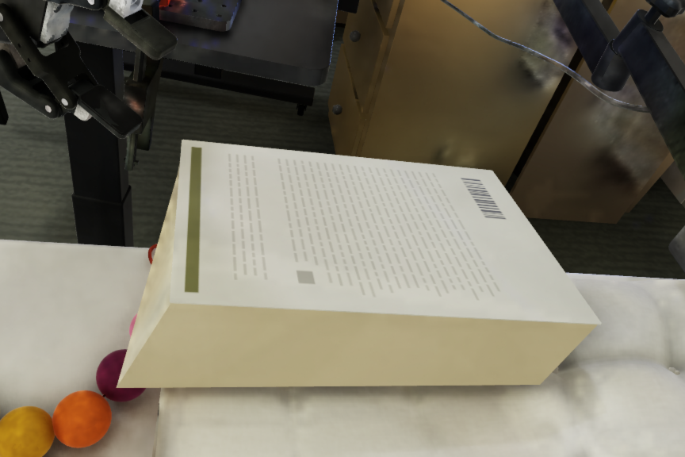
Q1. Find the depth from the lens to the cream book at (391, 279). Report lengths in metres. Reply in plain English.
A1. Roughly 0.289 meters.

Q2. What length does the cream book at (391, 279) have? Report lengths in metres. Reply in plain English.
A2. 0.214 meters.

